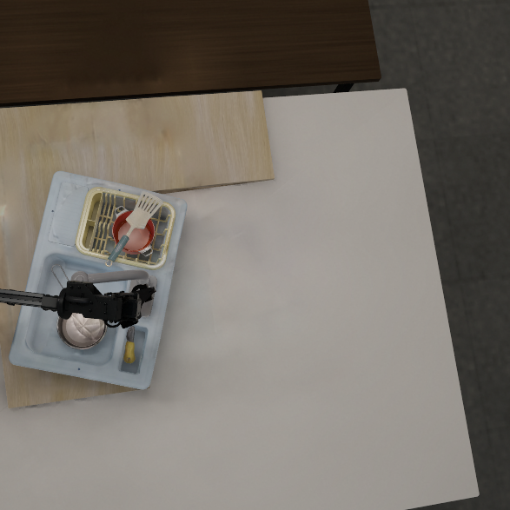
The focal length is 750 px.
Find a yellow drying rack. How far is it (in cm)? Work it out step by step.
Position in the image: (86, 225)
Edge pixels: (97, 257), (114, 190)
Size in the image = sqrt((114 - 97)^2 + (257 - 190)^2) = 69 px
Real size: about 14.3 cm
Distance from the camera = focal length * real size / size in the image = 750 * 14.3 / 69 = 155.4 cm
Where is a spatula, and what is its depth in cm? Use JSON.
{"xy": [140, 214], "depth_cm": 152.9}
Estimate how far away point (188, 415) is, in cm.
158.0
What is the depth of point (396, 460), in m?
1.641
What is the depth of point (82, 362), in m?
1.468
